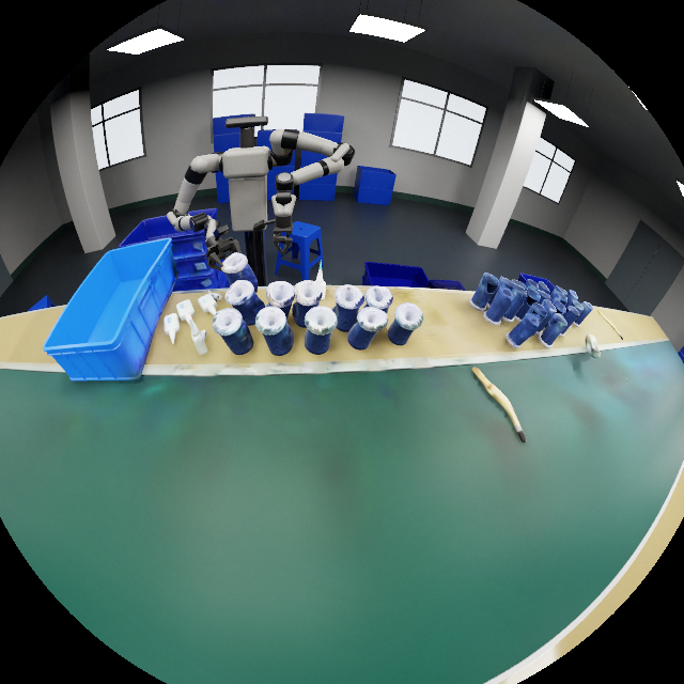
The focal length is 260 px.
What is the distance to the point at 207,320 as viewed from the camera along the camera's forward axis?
33.92 inches

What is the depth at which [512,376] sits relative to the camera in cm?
85.3

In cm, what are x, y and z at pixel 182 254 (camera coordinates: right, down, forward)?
(-89.5, -48.8, 124.1)

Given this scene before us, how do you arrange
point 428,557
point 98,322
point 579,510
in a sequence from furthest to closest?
point 98,322, point 579,510, point 428,557

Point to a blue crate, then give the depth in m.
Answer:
[100, 333], 0.737 m

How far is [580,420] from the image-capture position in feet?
2.409

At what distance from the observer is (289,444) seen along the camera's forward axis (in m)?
0.623

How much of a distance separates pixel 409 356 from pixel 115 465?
966 mm

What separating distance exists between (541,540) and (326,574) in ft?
2.003

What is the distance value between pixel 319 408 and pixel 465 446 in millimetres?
433

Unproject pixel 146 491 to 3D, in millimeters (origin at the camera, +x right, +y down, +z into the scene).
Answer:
(-490, 375, 463)

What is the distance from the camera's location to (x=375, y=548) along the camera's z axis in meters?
0.467

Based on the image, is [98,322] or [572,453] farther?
[98,322]

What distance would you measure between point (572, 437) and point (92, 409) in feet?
5.493

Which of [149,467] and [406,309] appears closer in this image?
[149,467]

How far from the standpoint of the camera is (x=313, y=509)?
0.521 metres

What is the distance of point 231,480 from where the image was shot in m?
0.536

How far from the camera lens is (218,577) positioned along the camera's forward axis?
14.57 inches
